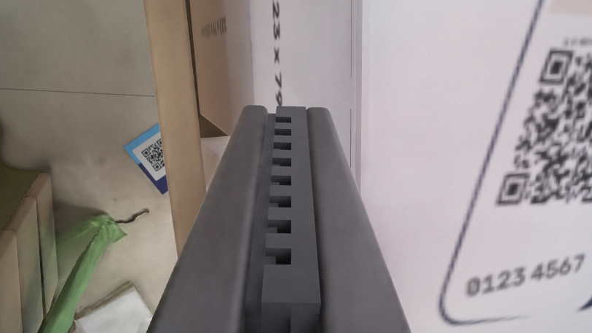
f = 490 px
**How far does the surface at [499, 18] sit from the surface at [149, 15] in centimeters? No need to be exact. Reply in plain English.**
They're about 10 cm apart.

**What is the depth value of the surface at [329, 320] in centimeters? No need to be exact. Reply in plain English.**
The surface at [329, 320] sits about 3 cm away.

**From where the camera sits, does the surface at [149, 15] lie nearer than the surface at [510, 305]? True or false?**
False

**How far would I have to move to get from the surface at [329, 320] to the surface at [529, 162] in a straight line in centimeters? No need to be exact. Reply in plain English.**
Estimated: 9 cm.

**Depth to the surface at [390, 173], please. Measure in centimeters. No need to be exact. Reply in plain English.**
About 9 cm from the camera.

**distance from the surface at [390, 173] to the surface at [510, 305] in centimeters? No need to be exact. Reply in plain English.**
They're about 5 cm apart.

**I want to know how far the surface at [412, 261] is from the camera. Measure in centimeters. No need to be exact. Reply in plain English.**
Estimated at 10 cm.

